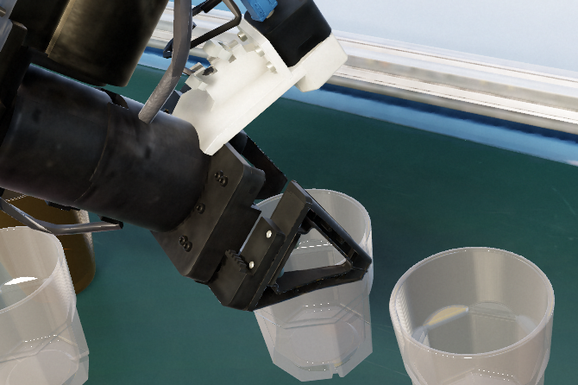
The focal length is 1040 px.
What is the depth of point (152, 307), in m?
0.705
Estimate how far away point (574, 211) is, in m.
0.719
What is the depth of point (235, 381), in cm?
63.8
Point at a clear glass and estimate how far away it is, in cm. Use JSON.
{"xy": [493, 314], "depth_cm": 57.8}
